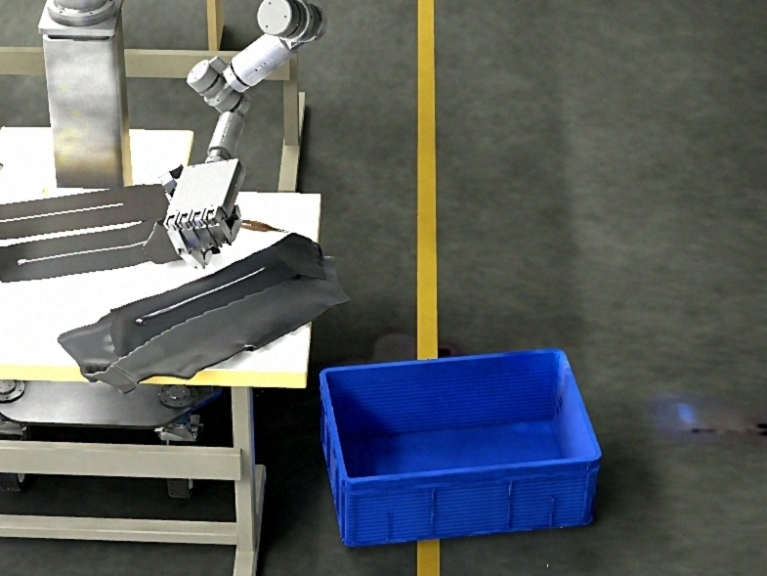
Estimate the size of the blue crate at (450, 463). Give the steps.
Physical size ~ 57.9 cm
Edge pixels: (325, 458), (594, 433)
Size in the image = sqrt((594 - 325)**2 + (458 - 433)**2) = 270 px
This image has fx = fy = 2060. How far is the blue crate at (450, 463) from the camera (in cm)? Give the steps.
Depth = focal length * physical size / size in the image = 2060 * 57.9 / 270 = 441.8 cm
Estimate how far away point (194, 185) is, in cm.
387.7
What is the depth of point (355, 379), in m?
4.543
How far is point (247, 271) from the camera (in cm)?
391.4
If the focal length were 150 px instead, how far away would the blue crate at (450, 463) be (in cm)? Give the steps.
Depth = focal length * physical size / size in the image = 150 * 57.9 / 270 = 32.2 cm
